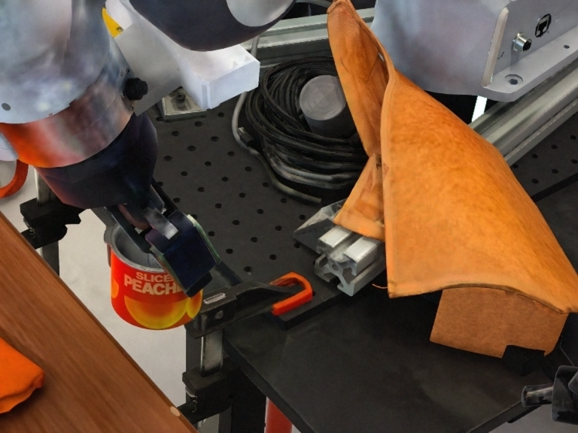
Give me the range from the camera to the black cable coil at column 285, row 149. Round it.

1.19 meters

Give me the range from the camera to the black orange clamp at column 247, row 301. Round it.

1.05 meters

Give me the range from the camera to the orange cloth at column 417, row 148. Round it.

1.10 meters

Give me the range from the camera to the spot at pixel column 374, row 416. Round it.

1.01 meters

Give me the range from the camera to the spot at pixel column 23, row 367. Round it.

1.00 meters

Give me the range from the camera to the spot at pixel column 390, row 249. Round it.

1.05 meters

How far would I have to move to get from the spot at pixel column 50, row 325 to the black orange clamp at column 247, row 301 in a straight line? Round it.

0.15 meters

how far is it the orange cloth at column 417, row 148 to the black cable coil at column 285, row 149
Round it.

0.14 meters

